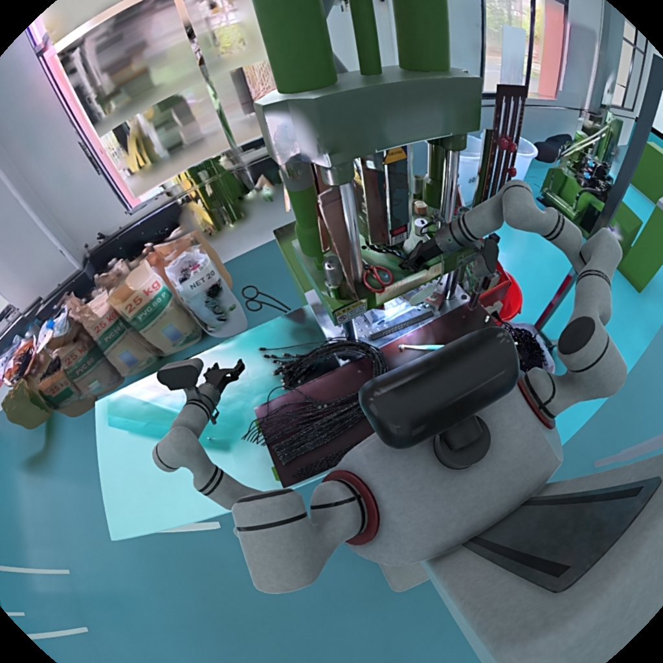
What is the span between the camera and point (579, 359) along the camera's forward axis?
0.28 meters

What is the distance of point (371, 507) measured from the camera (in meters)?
0.30

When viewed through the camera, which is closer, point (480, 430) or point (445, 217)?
point (480, 430)

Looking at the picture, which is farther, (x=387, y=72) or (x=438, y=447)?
(x=387, y=72)

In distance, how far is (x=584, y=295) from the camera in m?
0.34

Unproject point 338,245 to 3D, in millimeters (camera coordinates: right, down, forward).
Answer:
(14, -161, 537)

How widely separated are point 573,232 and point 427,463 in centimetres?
46.0

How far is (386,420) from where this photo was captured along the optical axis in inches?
10.00

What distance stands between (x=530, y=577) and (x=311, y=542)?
0.21 meters

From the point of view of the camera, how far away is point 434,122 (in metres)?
0.39

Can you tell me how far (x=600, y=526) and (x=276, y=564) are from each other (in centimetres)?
27.1

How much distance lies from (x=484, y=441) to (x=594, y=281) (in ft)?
1.07

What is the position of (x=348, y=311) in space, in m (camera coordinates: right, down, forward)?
(0.038, -0.046, 0.690)

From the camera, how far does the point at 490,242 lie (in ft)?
1.78

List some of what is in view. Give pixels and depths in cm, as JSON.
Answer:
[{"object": "dark grey bar", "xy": [373, 337], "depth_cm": 88.4}]

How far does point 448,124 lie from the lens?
403mm

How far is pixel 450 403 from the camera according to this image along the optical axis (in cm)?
24.9

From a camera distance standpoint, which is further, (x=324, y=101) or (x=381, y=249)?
(x=381, y=249)
